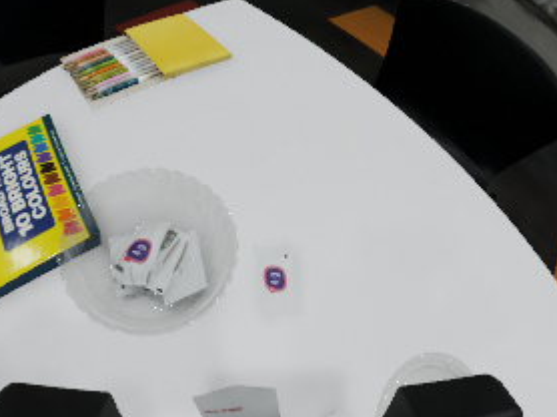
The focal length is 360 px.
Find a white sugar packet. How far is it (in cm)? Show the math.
Position in the image: (179, 243)
Endpoints: (154, 292), (181, 230)
Size in the image = sqrt((181 - 154)**2 + (292 - 230)**2) = 68 px
Physical size ~ 5.3 cm
Distance from the camera = focal length * physical size / size in the image = 360 * 5.3 / 68 = 28.1 cm
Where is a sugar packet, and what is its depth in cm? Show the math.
Position in the image: (135, 273)
Endpoints: (127, 284), (151, 220)
Size in the image = sqrt((151 - 127)**2 + (284 - 220)**2) = 68 px
Physical size ~ 5.4 cm
Distance from the camera = focal length * physical size / size in the image = 360 * 5.4 / 68 = 28.6 cm
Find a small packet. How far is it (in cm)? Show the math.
Position in the image: (273, 285)
Endpoints: (272, 246), (280, 314)
Size in the image = sqrt((280 - 272)**2 + (314 - 246)**2) = 68 px
Physical size ~ 5.9 cm
Distance from the camera = focal length * physical size / size in the image = 360 * 5.9 / 68 = 31.2 cm
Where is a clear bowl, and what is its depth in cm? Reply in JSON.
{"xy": [109, 201], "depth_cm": 26.5}
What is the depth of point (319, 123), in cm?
38.1
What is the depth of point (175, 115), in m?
0.36
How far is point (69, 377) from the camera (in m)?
0.25
